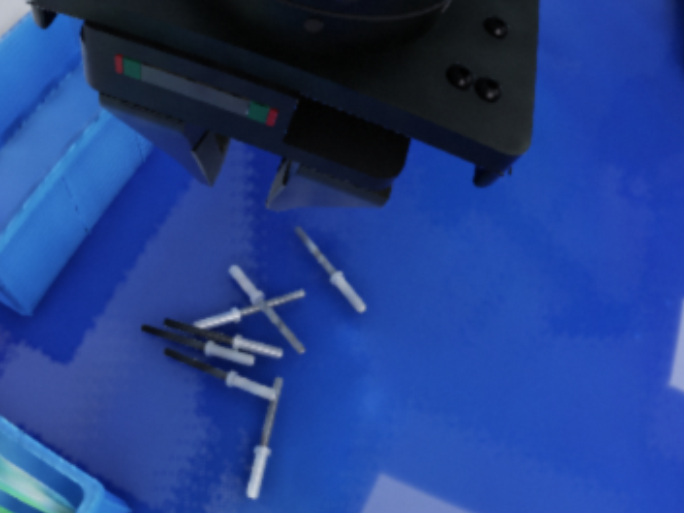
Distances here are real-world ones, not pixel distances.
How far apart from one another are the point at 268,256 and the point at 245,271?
0.040 ft

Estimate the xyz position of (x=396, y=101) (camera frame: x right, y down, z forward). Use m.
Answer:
(0.010, -0.027, 0.102)

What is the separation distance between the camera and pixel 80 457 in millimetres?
204

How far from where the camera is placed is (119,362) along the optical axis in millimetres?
224

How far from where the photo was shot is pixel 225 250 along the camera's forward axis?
0.831 feet

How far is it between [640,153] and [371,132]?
0.251 metres

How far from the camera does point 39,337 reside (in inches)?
8.84

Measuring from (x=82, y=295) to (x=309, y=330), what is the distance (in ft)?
0.318

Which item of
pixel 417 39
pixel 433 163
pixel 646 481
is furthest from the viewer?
pixel 433 163

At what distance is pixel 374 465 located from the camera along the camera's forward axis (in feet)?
0.707

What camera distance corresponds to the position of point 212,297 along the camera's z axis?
0.242 metres

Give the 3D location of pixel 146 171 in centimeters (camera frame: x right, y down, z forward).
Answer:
(-9.2, -4.0, 27.0)

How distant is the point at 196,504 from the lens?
20.1 centimetres

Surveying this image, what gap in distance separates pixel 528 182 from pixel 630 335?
91 mm

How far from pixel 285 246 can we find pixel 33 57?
0.161 meters

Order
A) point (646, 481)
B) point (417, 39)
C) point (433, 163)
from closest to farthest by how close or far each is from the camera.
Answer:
point (417, 39) → point (646, 481) → point (433, 163)

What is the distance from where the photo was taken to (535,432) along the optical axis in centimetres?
22.7

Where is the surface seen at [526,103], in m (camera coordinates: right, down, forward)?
(0.036, -0.030, 0.112)

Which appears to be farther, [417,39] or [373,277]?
[373,277]

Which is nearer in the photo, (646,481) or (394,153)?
(394,153)

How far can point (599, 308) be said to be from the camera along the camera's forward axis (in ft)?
0.848

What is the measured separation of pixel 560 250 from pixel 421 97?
191 mm
